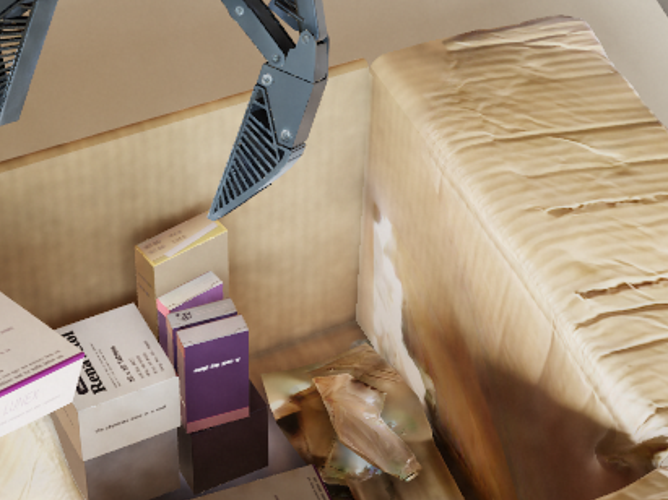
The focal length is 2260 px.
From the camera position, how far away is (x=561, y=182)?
125.4 cm

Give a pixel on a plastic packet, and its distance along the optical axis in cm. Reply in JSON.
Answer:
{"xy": [366, 434], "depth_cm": 137.1}

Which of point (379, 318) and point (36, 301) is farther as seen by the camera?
point (379, 318)

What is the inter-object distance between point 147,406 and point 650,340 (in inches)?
11.93

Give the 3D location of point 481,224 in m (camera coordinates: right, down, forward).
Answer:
(0.082, -0.014, 1.248)

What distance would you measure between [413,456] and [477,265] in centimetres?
14.9

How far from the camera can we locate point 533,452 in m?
1.257

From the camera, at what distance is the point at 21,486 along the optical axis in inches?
43.04

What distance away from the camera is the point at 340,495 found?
1.370 meters

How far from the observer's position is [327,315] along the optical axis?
145.8 cm

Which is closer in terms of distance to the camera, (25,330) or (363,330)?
(25,330)

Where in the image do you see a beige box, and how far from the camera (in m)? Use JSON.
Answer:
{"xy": [207, 241], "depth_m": 1.301}

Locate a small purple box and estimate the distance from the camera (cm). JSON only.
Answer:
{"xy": [202, 372], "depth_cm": 129.6}

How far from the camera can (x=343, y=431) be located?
1.372m

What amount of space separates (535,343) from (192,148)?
0.768ft

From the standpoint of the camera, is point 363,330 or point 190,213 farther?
point 363,330

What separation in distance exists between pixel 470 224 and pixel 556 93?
110 mm

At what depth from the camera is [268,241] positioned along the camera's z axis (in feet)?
4.548

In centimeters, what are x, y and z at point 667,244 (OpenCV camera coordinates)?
(18.1, -0.3, 123.2)

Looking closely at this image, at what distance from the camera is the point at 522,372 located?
124.7 cm
